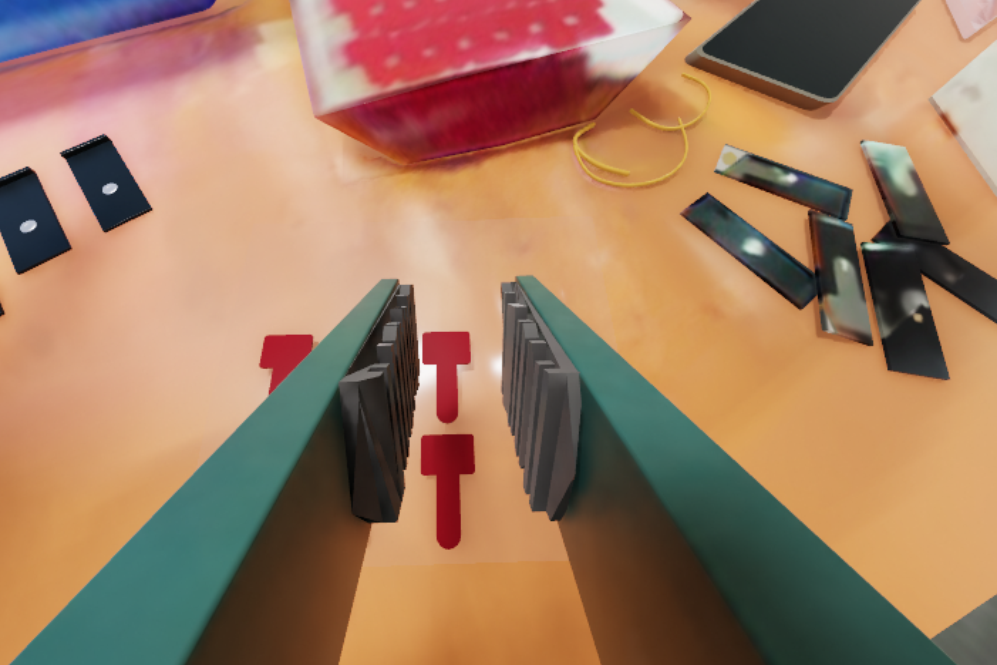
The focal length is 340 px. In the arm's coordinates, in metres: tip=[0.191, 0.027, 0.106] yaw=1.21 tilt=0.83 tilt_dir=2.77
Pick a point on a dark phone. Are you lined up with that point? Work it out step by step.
Dark phone: pixel (824, 24)
Where the gripper would land if it went straight down: (457, 382)
Gap right in the picture ≈ 0.220 m
Gap up in the picture ≈ 0.209 m
Picture right, in the arm's axes = (cos(yaw), sin(yaw)) = (cos(1.21), sin(1.21)) = (0.353, 0.936)
Picture up, in the arm's axes = (-sin(yaw), cos(yaw)) = (-0.936, 0.353)
Move = gap right × picture right + gap up × picture up = 0.220 × (0.353, 0.936) + 0.209 × (-0.936, 0.353) = (-0.118, 0.280) m
Target = tip + move = (0.191, 0.027) + (-0.118, 0.280) = (0.073, 0.307) m
Distance to move = √((-0.118)² + 0.280²) = 0.304 m
Lined up (within 0.02 m)? 0.304 ≥ 0.02, so no
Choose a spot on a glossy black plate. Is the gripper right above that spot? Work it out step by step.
Glossy black plate: pixel (841, 275)
Where the gripper would land if it went straight down: (457, 382)
Gap right in the picture ≈ 0.167 m
Gap up in the picture ≈ 0.044 m
Picture right, in the arm's axes = (cos(yaw), sin(yaw)) = (cos(1.21), sin(1.21)) = (0.353, 0.936)
Picture up, in the arm's axes = (-sin(yaw), cos(yaw)) = (-0.936, 0.353)
Move = gap right × picture right + gap up × picture up = 0.167 × (0.353, 0.936) + 0.044 × (-0.936, 0.353) = (0.018, 0.172) m
Target = tip + move = (0.191, 0.027) + (0.018, 0.172) = (0.209, 0.199) m
Distance to move = √(0.018² + 0.172²) = 0.173 m
Lined up (within 0.02 m)? 0.173 ≥ 0.02, so no
